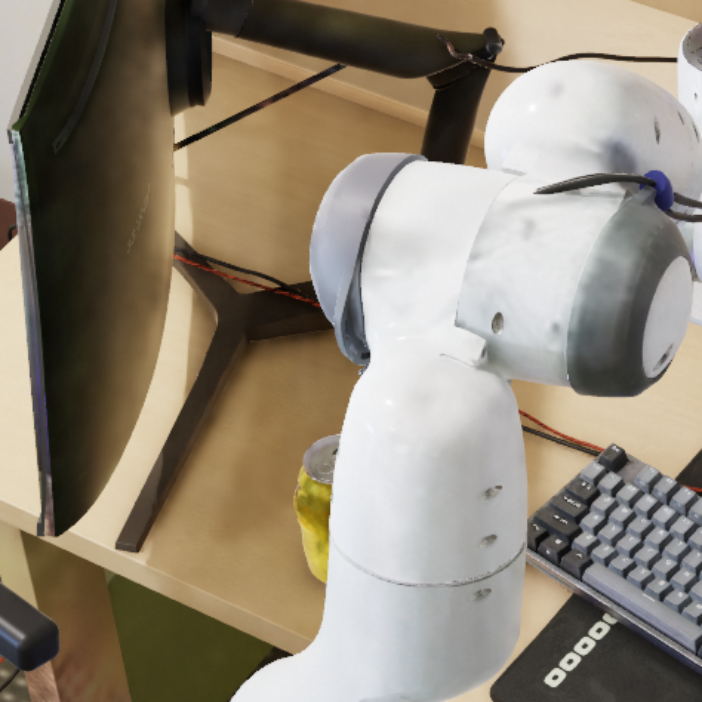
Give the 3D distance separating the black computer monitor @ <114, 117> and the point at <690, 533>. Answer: 0.58 meters
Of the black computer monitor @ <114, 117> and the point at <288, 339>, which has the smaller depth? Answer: the black computer monitor @ <114, 117>
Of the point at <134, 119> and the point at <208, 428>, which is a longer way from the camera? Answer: the point at <208, 428>
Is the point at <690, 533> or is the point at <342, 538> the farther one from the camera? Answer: the point at <690, 533>
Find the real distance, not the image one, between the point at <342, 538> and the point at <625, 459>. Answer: 0.82 meters
